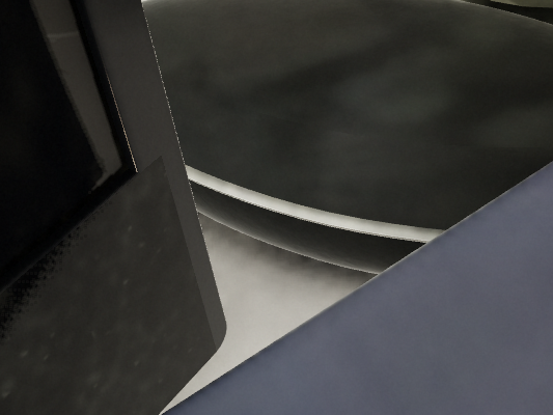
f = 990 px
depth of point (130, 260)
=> Its depth is about 17.7 centimetres.
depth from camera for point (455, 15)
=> Somewhere near 24.5 centimetres.
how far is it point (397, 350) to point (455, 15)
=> It's about 16.4 centimetres.
